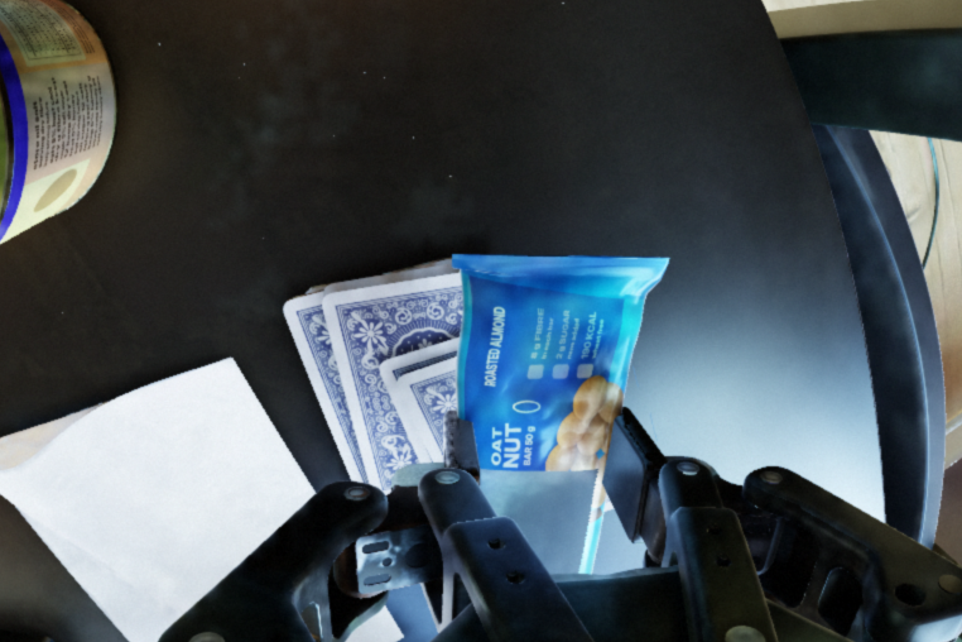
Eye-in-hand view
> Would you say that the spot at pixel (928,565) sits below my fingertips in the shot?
yes
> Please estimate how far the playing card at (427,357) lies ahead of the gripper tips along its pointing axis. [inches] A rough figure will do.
2
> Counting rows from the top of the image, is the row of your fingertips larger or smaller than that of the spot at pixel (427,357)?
larger
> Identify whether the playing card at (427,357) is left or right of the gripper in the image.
left
